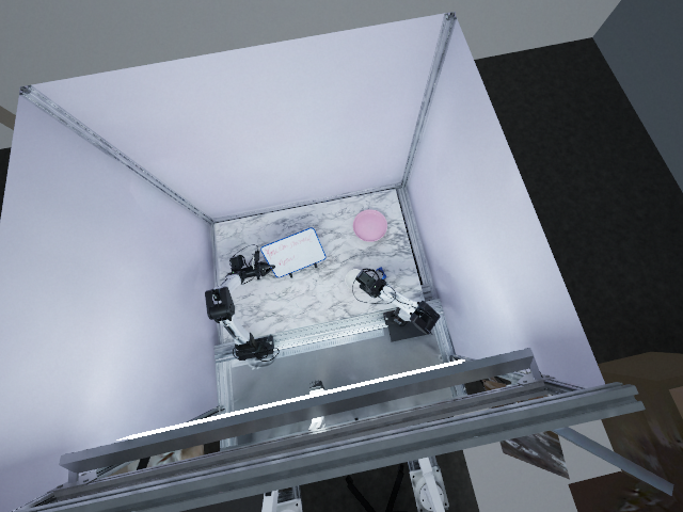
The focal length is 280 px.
how far is the whiteboard @ (310,249) from the spot at (276,320) in real life
In metres, please. Roughly is fine. Just the number. 0.4
Which one is closer up, the spot at (208,480) or the pink plate @ (371,224)? spot at (208,480)
Please give distance of the spot at (252,322) from the pink plate @ (371,224). In metres, please. Roughly is fine. Just the number. 0.9
At what distance from the camera does the whiteboard @ (310,249) appear? In metres, please. Roughly is fine. Just the number. 1.5
From the viewpoint of this shot, is the spot at (252,322) under 0.7 metres away? Nope.
In this image, is the spot at (193,212) over 3.4 metres away from the camera? Nope.
Quick one: depth of the spot at (276,320)? In metres, please. Roughly is fine. Just the number. 1.5
